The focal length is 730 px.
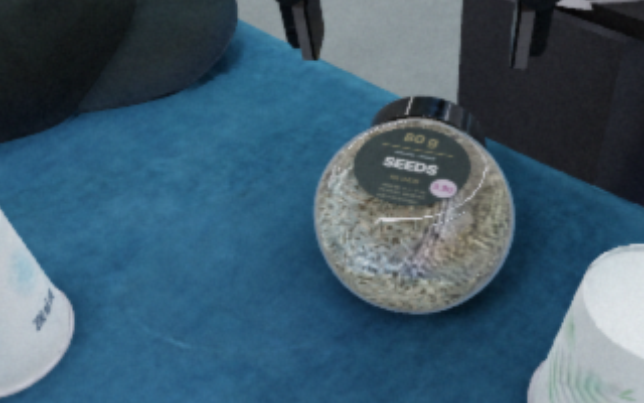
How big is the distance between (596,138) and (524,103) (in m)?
0.066

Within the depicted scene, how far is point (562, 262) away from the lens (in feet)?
1.266

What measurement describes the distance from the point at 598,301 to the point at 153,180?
0.277 m

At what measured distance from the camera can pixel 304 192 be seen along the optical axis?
43.6cm

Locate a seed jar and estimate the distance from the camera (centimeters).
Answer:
[415,240], 32.5 centimeters

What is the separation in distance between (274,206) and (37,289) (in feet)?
0.471

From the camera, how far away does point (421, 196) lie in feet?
1.086

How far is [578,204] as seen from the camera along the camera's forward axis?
413mm

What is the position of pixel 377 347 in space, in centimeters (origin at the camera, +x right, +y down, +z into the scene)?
(2.6, 6.9, 35.8)

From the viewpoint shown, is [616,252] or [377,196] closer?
[616,252]

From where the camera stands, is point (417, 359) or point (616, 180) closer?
point (417, 359)

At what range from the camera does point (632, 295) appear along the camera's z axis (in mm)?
275

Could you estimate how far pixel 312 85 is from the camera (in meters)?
0.511

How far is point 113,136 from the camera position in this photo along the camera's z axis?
19.25 inches

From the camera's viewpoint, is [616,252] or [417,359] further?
[417,359]

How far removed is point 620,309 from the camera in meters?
0.271

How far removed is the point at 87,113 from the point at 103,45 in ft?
0.167

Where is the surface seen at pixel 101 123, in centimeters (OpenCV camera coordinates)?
(-15.6, -5.5, 50.0)
